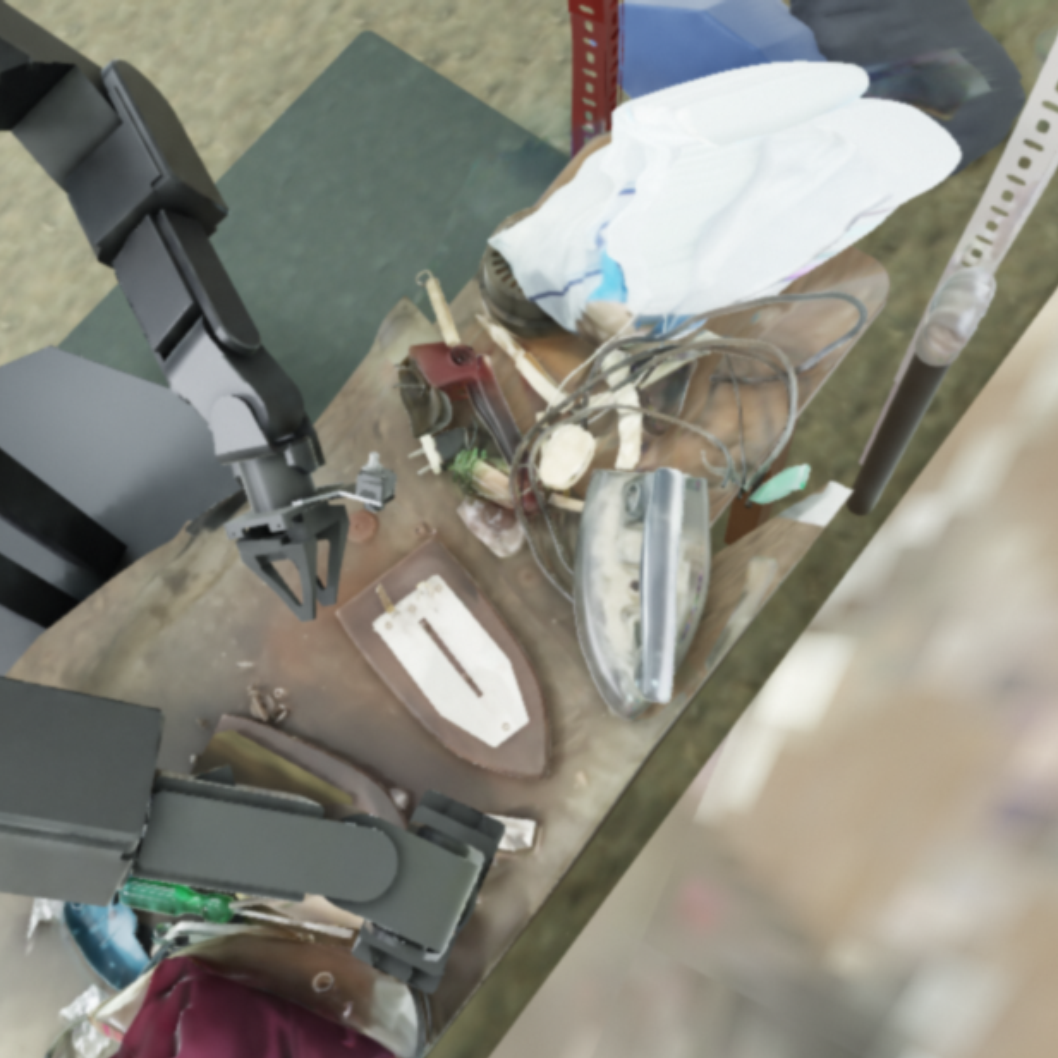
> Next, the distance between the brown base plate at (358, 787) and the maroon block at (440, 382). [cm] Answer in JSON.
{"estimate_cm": 39.1}
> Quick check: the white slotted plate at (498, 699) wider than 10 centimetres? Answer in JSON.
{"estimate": false}
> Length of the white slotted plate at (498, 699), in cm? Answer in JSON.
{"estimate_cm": 16.6}
